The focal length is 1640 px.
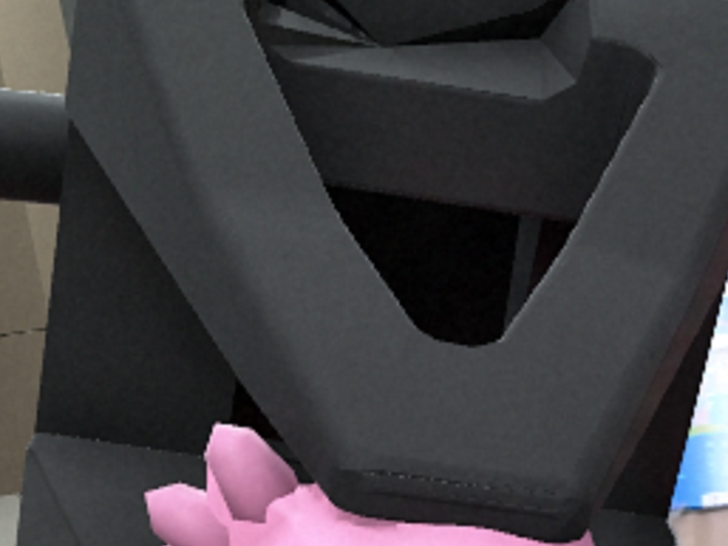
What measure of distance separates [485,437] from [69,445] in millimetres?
81

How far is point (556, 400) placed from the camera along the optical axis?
0.101 meters

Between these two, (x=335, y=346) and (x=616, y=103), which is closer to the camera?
(x=335, y=346)

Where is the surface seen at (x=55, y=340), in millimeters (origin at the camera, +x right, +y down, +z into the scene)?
(-32, 7, 168)

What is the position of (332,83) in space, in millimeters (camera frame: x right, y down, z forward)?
(-3, -17, 145)

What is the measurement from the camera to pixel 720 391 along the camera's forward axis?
1.096 m

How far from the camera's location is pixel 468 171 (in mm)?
148

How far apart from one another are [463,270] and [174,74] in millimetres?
67

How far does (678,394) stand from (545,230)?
0.076ft

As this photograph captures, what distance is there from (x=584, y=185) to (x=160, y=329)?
0.048m

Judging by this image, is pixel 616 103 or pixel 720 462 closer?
pixel 616 103

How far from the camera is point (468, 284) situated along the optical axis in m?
0.190

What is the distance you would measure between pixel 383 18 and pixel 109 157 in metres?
0.030

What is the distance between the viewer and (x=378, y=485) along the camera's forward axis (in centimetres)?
9.2

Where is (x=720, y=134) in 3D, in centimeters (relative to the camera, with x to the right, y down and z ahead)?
(2.9, -1.1, 13.5)

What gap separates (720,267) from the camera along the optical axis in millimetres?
134

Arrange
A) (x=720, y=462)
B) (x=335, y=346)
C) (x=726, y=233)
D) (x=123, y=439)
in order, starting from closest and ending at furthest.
(x=335, y=346)
(x=726, y=233)
(x=123, y=439)
(x=720, y=462)

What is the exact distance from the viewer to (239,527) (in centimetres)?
9.7

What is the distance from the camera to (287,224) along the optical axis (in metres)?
0.116

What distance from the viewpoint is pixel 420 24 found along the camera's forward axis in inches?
6.04

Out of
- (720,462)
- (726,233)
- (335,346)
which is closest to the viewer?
(335,346)

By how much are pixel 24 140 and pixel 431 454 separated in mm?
117
